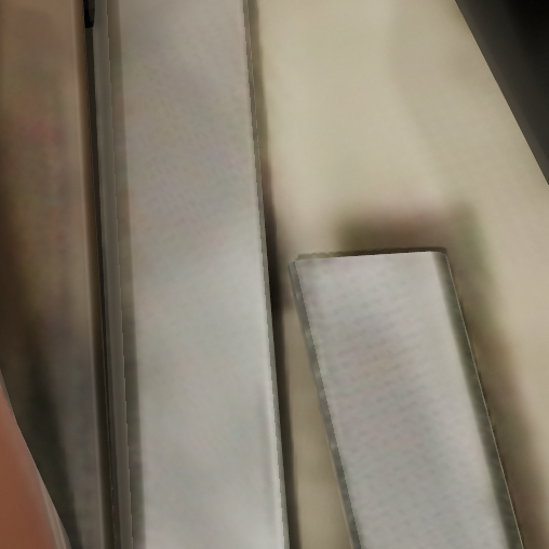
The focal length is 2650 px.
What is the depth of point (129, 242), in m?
0.470
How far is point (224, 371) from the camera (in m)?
0.458
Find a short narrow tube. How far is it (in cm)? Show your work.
Location: (386, 402)
Edge pixels: (330, 461), (490, 424)
Span in pixels = √((490 − 330)² + (461 − 424)²) = 164 px
Actual span ≈ 2.9 cm
Depth = focal length × actual span / span in pixels = 2650 × 2.9 / 164 = 46.9 cm
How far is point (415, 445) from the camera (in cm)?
46.1
